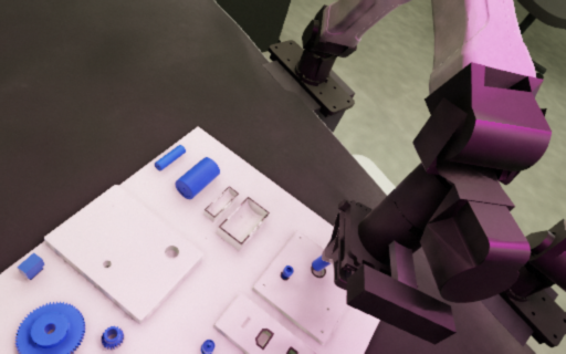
Depth of the large blue cylinder seen at x=199, y=175 from the viewer? Answer in m. Use a full sentence.
Answer:
In camera coordinates, the large blue cylinder seen at x=199, y=175 has a depth of 0.549 m.
Depth of the narrow blue cylinder seen at x=158, y=165 from the viewer? Answer in m. Use a full sentence.
Answer:
In camera coordinates, the narrow blue cylinder seen at x=158, y=165 has a depth of 0.565 m.
Depth of the surface at x=100, y=346 from the viewer? Answer in m. Use a full sentence.
Answer:
In camera coordinates, the surface at x=100, y=346 has a depth of 0.427 m.
Depth of the surface at x=521, y=301 from the viewer? Answer in m. Use a full sentence.
Answer:
In camera coordinates, the surface at x=521, y=301 has a depth of 0.613 m.
Depth of the large blue gear seen at x=63, y=323 from the viewer? Answer in m. Use a full sentence.
Answer:
In camera coordinates, the large blue gear seen at x=63, y=323 has a depth of 0.412 m.
Depth of the small blue gear seen at x=104, y=341 from the viewer? Answer in m. Use a full sentence.
Answer:
In camera coordinates, the small blue gear seen at x=104, y=341 has a depth of 0.422 m.
How far is the surface at x=300, y=33 from where the picture was taken? Answer in m. Use a full sentence.
Answer:
The surface at x=300, y=33 sits 2.229 m from the camera.
